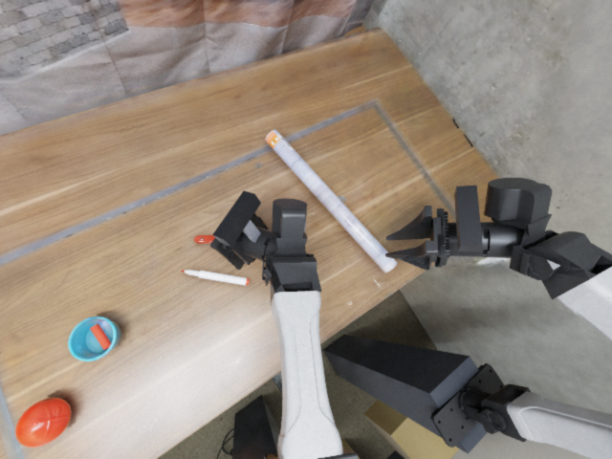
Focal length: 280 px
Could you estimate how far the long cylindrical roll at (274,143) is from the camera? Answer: about 692 mm
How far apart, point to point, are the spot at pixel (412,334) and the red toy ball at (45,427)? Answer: about 1550 mm
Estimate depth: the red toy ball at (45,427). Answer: about 416 mm
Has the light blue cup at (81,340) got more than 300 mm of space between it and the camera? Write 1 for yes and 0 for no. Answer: 1
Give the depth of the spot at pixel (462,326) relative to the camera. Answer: about 1312 mm
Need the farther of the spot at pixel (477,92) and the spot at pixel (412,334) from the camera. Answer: the spot at pixel (412,334)
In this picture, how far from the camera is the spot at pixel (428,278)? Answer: about 1364 mm
